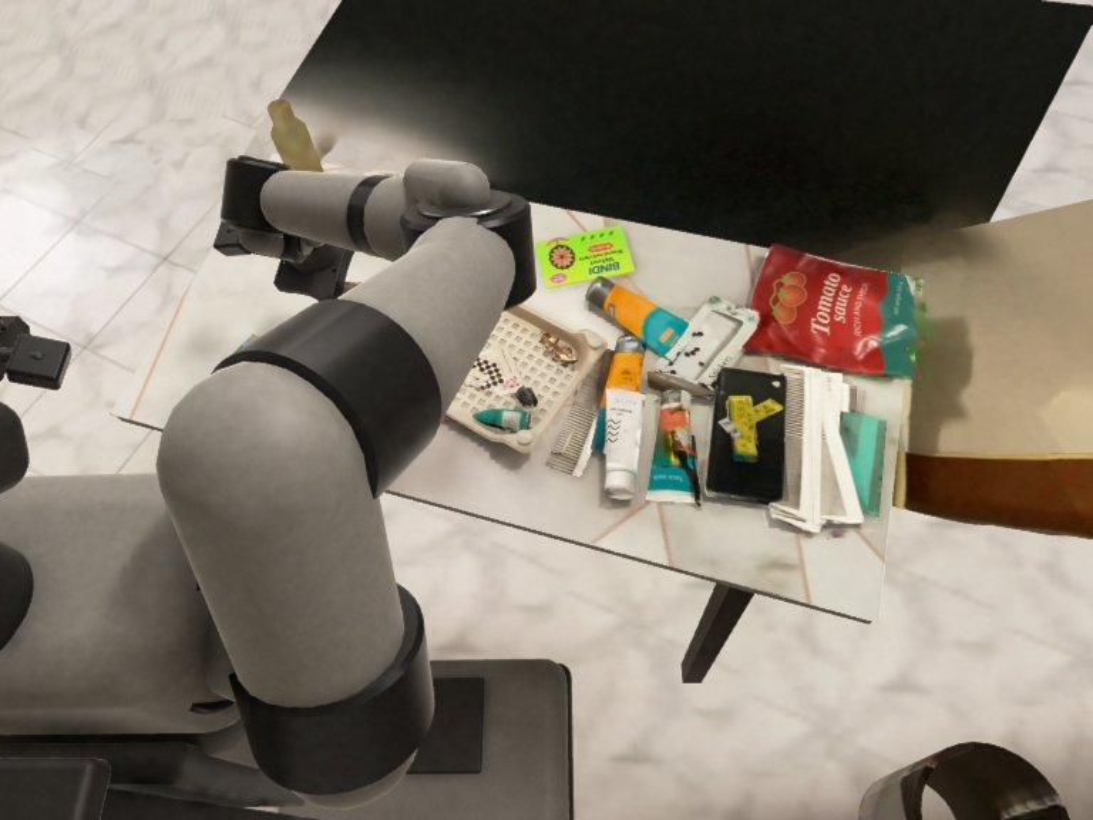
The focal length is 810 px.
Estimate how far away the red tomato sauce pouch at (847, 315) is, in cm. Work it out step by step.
Actual size ≈ 20.1 cm
Edges: (753, 293), (916, 332)
Size in the image = sqrt((916 - 753)^2 + (332 - 293)^2) = 168 px
Distance from the camera = focal length * actual size / size in the image = 810 * 20.1 / 168 = 96.9 cm
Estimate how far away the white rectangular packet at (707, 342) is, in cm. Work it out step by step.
Actual size ≈ 7.7 cm
Edges: (687, 327), (735, 364)
Size in the image = sqrt((735 - 687)^2 + (364 - 327)^2) = 61 px
Distance from the camera = focal length * actual size / size in the image = 810 * 7.7 / 61 = 102.2 cm
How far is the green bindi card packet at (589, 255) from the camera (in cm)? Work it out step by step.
Actual size ≈ 11.8 cm
Edges: (541, 265), (627, 248)
Size in the image = sqrt((627 - 541)^2 + (265 - 248)^2) = 88 px
Distance from the camera = focal length * actual size / size in the image = 810 * 11.8 / 88 = 108.6 cm
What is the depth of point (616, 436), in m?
0.918
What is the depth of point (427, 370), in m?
0.368
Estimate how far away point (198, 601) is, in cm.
38.7
